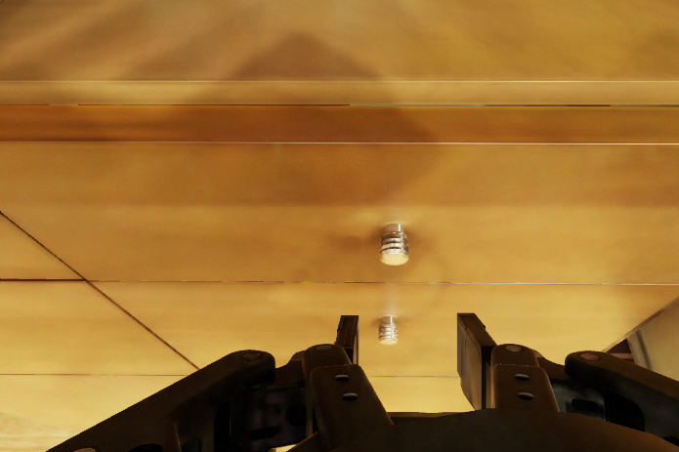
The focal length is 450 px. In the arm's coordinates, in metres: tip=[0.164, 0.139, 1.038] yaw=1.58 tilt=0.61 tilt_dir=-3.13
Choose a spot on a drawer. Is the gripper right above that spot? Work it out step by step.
Drawer: pixel (22, 260)
Going straight down, the gripper lands: below the image
Offset right in the image: about -0.199 m
Offset up in the image: about 0.057 m
Image right, in the arm's axes = (cos(yaw), sin(yaw)) = (cos(1.58), sin(1.58)) = (-0.009, 1.000)
Image up, in the arm's axes = (-sin(yaw), cos(yaw)) = (-1.000, -0.009)
Move = offset right * image right + offset up * image up = -0.199 * (-0.009, 1.000) + 0.057 * (-1.000, -0.009) = (-0.055, -0.200) m
New position = tip + move = (0.164, 0.139) + (-0.055, -0.200) = (0.109, -0.061) m
Distance to move = sqrt((-0.055)^2 + (-0.200)^2) = 0.207 m
Lined up (within 0.02 m)? 0.207 >= 0.02, so no
